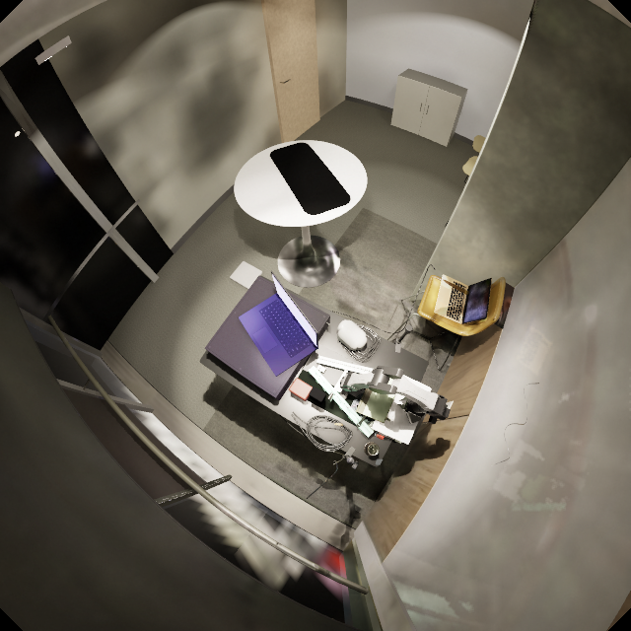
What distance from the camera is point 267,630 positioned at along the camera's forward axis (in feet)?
1.66

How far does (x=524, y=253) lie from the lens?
4.637 feet

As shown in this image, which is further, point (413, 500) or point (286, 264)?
point (286, 264)

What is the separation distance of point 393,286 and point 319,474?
1777 millimetres

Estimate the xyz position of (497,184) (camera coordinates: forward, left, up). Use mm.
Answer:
(1195, -914, 657)

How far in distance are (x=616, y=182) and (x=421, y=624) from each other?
1797 mm

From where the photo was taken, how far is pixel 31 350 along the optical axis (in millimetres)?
1055

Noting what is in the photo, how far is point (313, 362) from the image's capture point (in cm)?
146.3

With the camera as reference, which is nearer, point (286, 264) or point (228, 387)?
point (228, 387)

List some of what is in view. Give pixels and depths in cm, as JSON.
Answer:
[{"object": "cable coil", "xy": [307, 429], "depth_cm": 133.7}, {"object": "laptop", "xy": [292, 336], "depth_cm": 138.7}, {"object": "flat rounded slab", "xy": [302, 179], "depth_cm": 183.8}, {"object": "control box", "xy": [225, 346], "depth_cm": 139.1}, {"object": "yellow chair", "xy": [496, 293], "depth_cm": 160.5}]

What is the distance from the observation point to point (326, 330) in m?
1.54

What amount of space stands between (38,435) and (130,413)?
1323 millimetres

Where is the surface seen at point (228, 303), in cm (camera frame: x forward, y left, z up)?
(269.9, 81.9, 11.6)

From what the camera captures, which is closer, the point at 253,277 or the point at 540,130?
the point at 540,130

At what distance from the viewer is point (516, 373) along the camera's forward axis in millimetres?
1119

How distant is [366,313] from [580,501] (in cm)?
226.7

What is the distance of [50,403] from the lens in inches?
34.32

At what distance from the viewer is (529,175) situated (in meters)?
1.03
